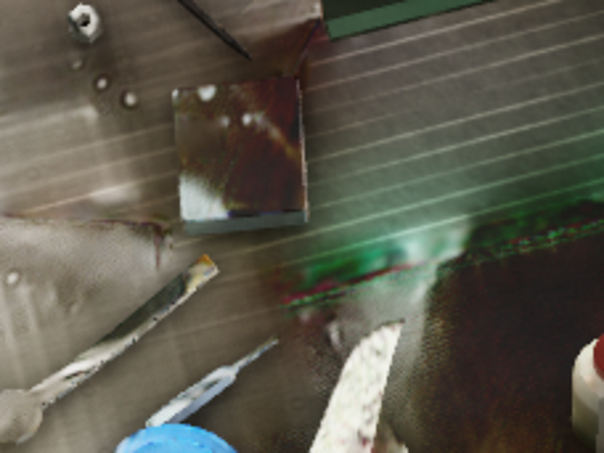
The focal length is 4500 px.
pixel (589, 345) depth from viewpoint: 6.9 feet
Distance (pixel (340, 393), pixel (597, 366)): 0.5 feet
estimated depth of pixel (597, 366): 6.8 feet
pixel (287, 104) camera depth: 7.3 feet
pixel (109, 356) z distance from camera: 7.2 feet
estimated depth of pixel (364, 380): 7.0 feet
direct distance pixel (321, 443)–pixel (287, 104): 0.6 feet
